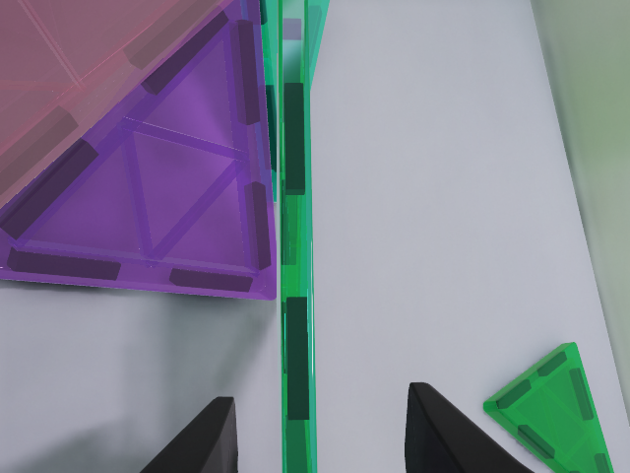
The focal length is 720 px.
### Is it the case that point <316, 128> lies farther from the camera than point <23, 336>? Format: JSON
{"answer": true}

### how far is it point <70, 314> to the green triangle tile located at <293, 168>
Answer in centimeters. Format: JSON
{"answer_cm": 4.9}

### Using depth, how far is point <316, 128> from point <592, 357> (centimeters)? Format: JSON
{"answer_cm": 17.4}

